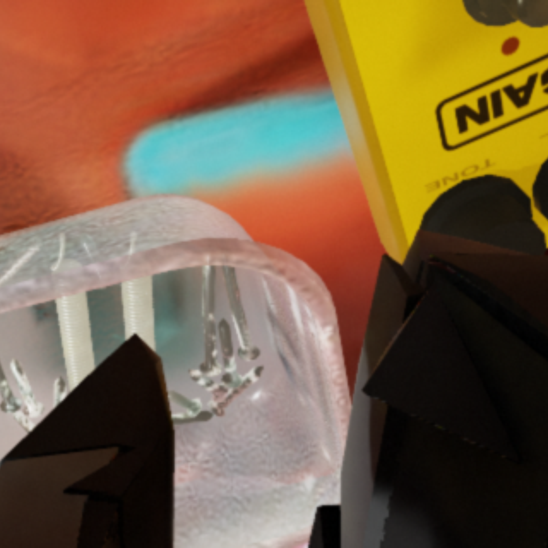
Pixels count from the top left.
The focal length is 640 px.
Looking down the gripper's axis, how far ahead of the tips is the small grey screw seen at column 242, row 327? Answer: ~93 millimeters
how far to the surface at column 526, row 112 from the fingertips Answer: ~91 millimeters
How far is the surface at column 545, row 165 from my fingertips? Answer: ~96 millimeters
How far must the arm move sideways so the gripper is aligned with the small grey screw seen at column 242, row 327? Answer: 10 millimeters to the right
